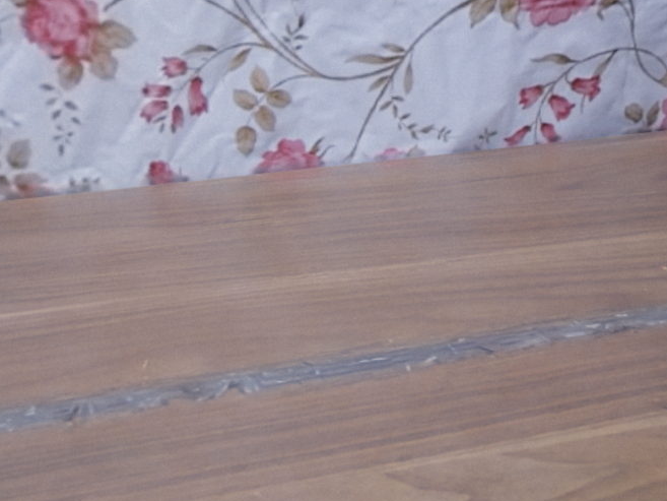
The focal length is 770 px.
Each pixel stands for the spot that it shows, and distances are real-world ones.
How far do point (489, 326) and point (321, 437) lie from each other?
0.435 feet

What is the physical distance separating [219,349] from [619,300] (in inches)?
9.59

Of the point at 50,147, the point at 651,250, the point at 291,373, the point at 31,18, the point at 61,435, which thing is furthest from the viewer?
the point at 50,147

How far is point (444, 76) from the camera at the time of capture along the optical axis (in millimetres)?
655

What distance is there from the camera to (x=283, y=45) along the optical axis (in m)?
0.620

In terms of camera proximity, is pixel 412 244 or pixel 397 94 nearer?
pixel 412 244

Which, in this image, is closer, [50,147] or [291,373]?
[291,373]

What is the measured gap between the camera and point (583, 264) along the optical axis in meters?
0.511

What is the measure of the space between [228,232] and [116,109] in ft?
0.493

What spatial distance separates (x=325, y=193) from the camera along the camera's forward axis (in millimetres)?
612

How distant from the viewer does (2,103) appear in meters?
0.594

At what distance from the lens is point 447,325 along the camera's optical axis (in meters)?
0.454

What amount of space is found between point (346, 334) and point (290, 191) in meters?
0.198

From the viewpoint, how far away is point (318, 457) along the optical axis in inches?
14.29

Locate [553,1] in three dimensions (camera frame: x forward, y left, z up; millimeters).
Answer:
(644, -183, 206)

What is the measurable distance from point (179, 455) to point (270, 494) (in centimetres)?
5.1

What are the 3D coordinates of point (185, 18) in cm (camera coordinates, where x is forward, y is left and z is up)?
(59.4, 11.4, 17.8)

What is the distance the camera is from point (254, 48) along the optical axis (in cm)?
61.7

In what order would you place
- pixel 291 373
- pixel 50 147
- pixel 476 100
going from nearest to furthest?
pixel 291 373
pixel 50 147
pixel 476 100

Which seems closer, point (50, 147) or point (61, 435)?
point (61, 435)

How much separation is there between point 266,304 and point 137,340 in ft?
0.264

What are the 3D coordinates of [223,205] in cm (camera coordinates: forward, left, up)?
(59.6, 8.5, 3.4)

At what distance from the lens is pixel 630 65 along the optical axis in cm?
69.2
